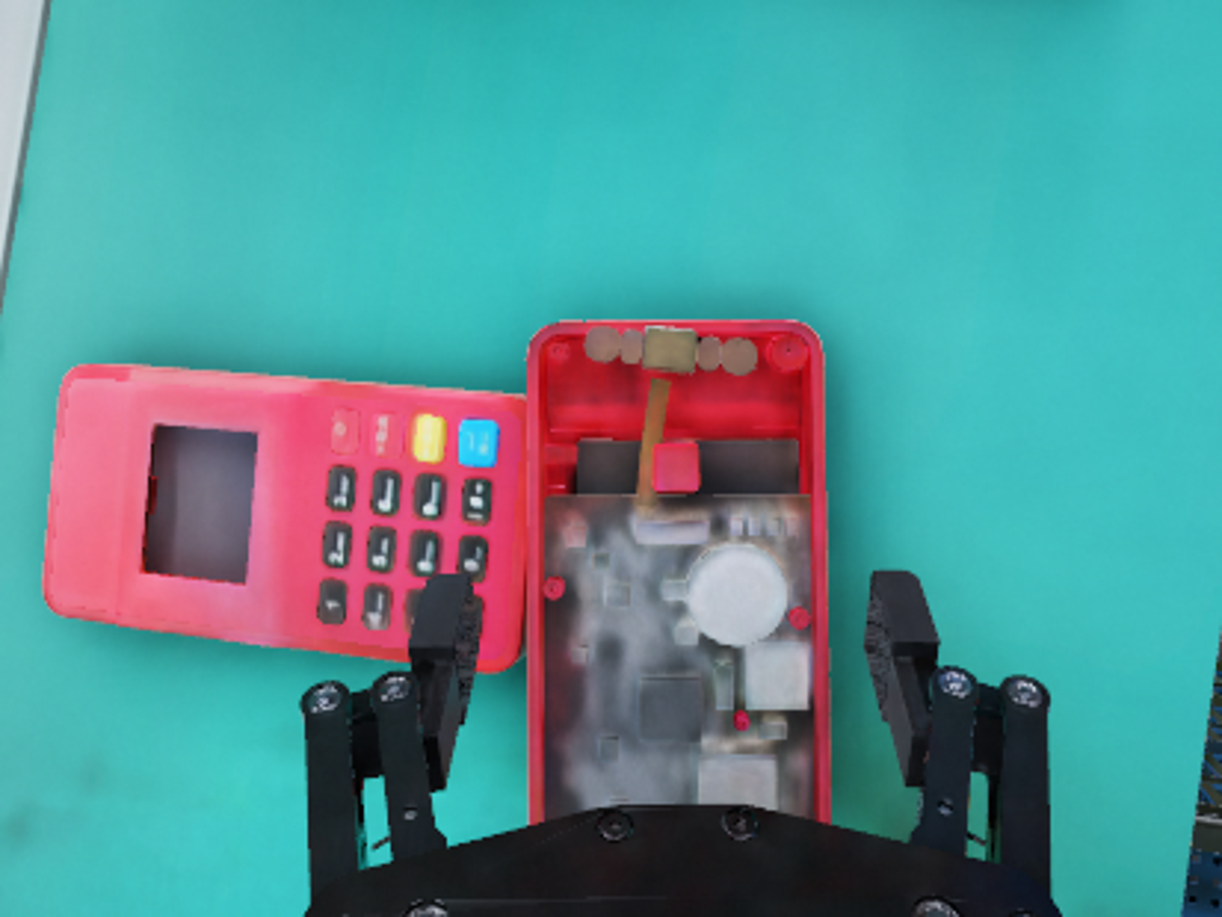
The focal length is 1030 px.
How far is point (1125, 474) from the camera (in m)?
0.216
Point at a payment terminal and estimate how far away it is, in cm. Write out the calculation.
Pixel: (676, 661)
Opposite edges: (527, 572), (828, 572)
Size in the image = 828 - 527 = 301 px
Physical size ≈ 6.2 cm
Depth = focal length * physical size / size in the image = 1030 * 6.2 / 301 = 21.2 cm
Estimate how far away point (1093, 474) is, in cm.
21.7
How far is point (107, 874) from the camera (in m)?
0.259
